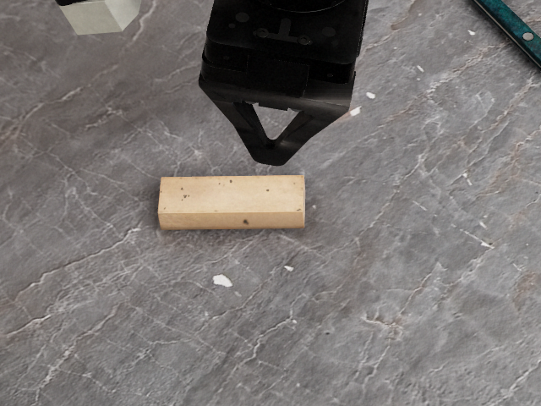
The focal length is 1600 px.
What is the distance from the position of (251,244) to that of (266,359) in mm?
71

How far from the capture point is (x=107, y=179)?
85.9 cm

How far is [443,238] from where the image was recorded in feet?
2.69

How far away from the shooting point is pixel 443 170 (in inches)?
33.41

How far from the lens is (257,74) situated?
2.284 feet

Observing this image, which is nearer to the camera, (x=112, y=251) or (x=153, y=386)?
(x=153, y=386)

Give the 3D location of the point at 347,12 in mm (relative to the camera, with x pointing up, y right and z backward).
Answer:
(83, 33, -702)

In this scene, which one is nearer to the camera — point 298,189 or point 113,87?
point 298,189

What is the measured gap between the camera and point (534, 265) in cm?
80.7

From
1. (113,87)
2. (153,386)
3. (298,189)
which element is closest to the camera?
(153,386)

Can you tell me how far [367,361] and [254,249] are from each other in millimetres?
89

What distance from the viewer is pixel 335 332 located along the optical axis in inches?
31.08

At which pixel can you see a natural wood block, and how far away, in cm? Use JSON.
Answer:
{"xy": [247, 210], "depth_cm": 82.1}

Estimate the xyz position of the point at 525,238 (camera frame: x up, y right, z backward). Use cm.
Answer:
(-1.8, 13.0, -81.8)

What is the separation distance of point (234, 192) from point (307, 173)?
46 mm

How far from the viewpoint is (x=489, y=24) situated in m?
0.91

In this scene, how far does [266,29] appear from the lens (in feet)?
2.27

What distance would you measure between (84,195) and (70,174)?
0.02 m
